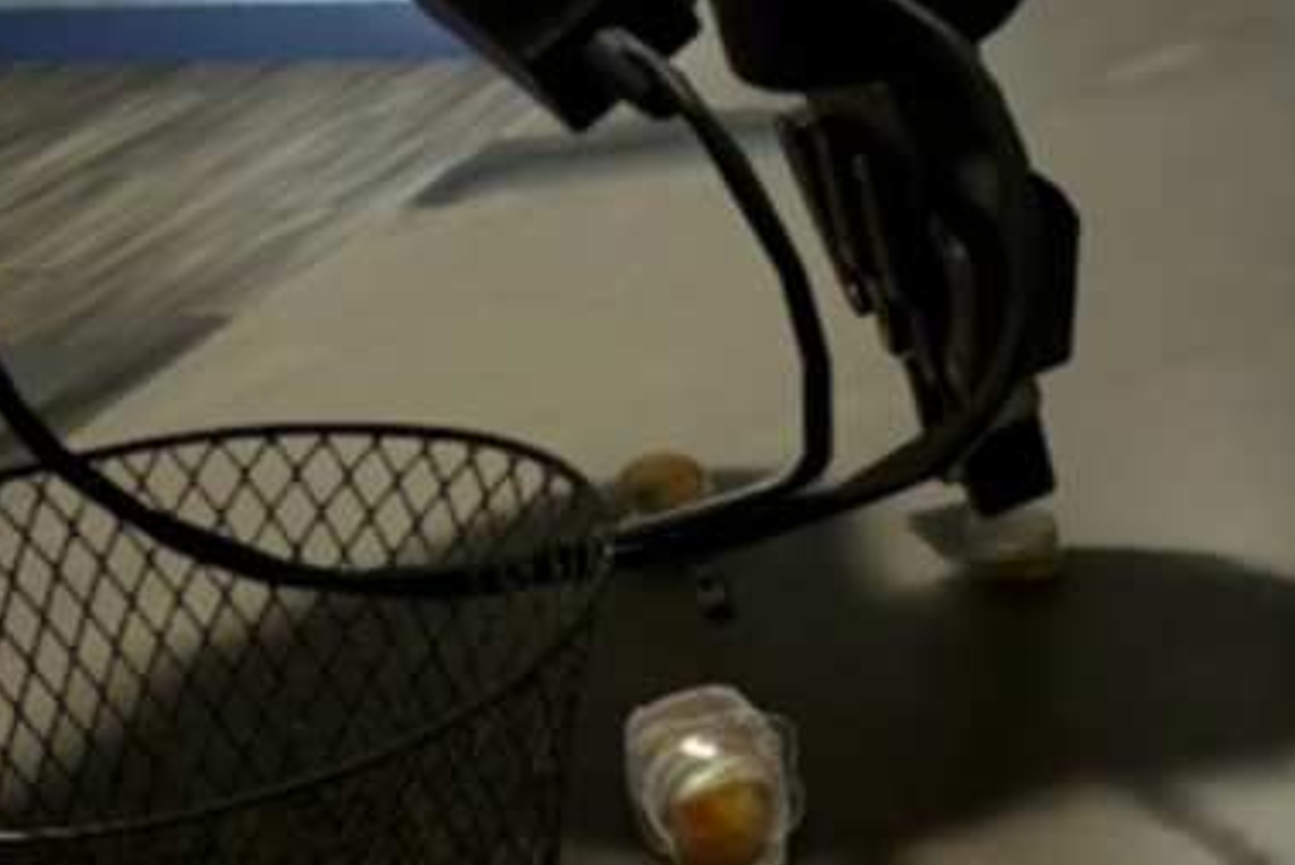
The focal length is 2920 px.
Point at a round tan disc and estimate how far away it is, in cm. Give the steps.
Pixel: (664, 490)
Edge pixels: (619, 480), (703, 480)
Size in pixels = 703 - 619 = 84 px
True size ≈ 2.3 cm
Depth = focal length * true size / size in pixels = 2920 * 2.3 / 84 = 80.0 cm
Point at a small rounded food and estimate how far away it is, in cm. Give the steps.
Pixel: (1037, 528)
Edge pixels: (963, 540), (1058, 529)
Size in pixels = sqrt((1058 - 963)^2 + (540 - 529)^2) = 96 px
True size ≈ 2.4 cm
Depth = focal length * true size / size in pixels = 2920 * 2.4 / 96 = 73.0 cm
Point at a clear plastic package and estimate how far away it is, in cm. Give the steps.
Pixel: (732, 774)
Edge pixels: (632, 794), (796, 773)
Size in pixels = sqrt((796 - 632)^2 + (794 - 773)^2) = 165 px
True size ≈ 3.7 cm
Depth = focal length * true size / size in pixels = 2920 * 3.7 / 165 = 65.5 cm
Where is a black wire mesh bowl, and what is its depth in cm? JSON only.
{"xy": [582, 617], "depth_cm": 55.1}
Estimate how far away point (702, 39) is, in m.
1.325
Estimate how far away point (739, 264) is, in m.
1.035
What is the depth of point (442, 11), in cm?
70.0
